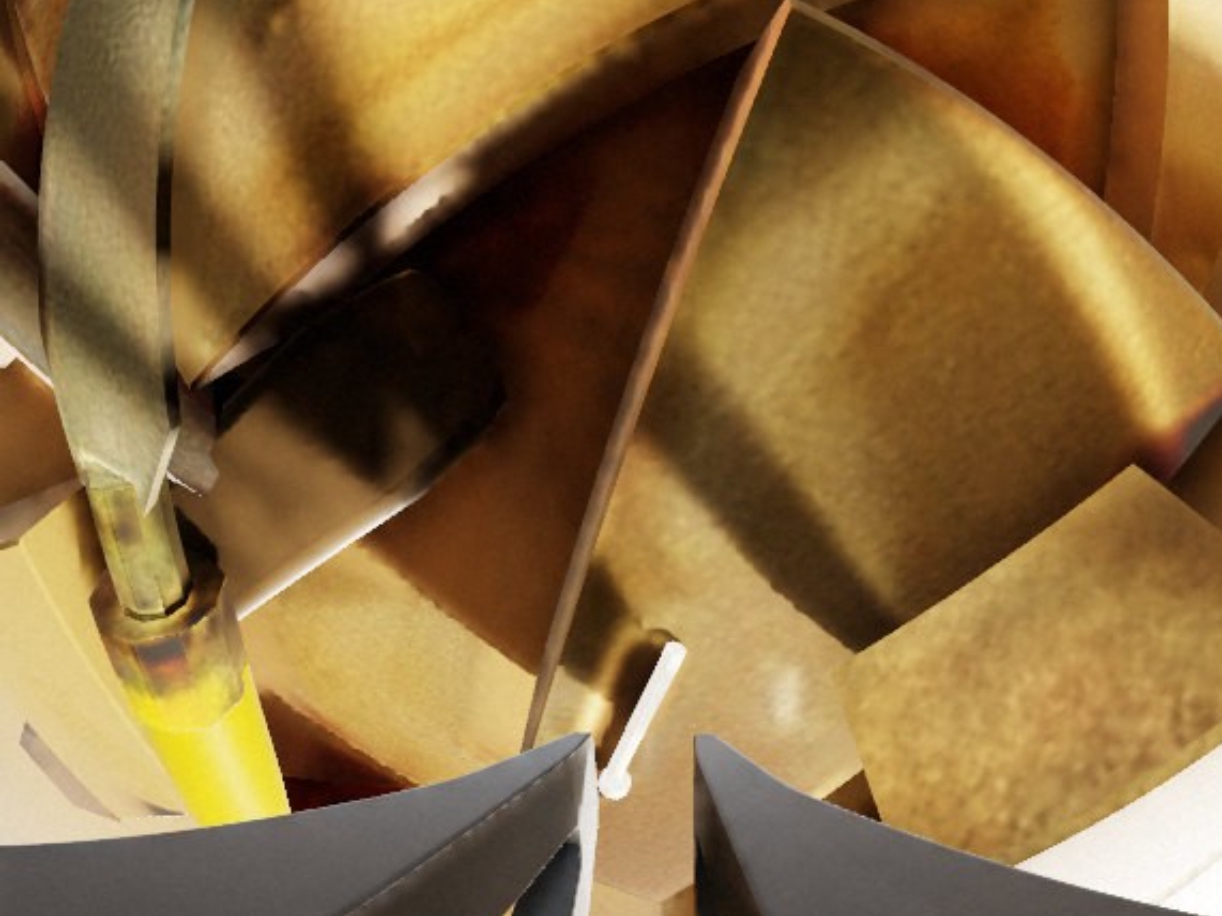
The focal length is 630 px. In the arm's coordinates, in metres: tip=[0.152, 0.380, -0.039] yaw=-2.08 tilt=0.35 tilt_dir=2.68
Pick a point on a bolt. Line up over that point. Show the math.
Bolt: pixel (615, 775)
Spot straight below the gripper: (646, 734)
Error right in the image ≈ -0.004 m
Error up in the image ≈ -0.007 m
Image right, in the arm's axes = (cos(yaw), sin(yaw)) = (cos(-2.08), sin(-2.08)) = (-0.487, -0.873)
Image up, in the arm's axes = (-sin(yaw), cos(yaw)) = (0.873, -0.487)
Move = error right × image right + error up × image up = -0.004 × (-0.487, -0.873) + (-0.007) × (0.873, -0.487) = (-0.004, 0.007) m
New position = tip + move = (0.152, 0.380) + (-0.004, 0.007) = (0.148, 0.387) m
Distance to move = √((-0.004)² + 0.007²) = 0.008 m
Lined up to begin with (within 0.02 m)? 0.008 < 0.02, so yes
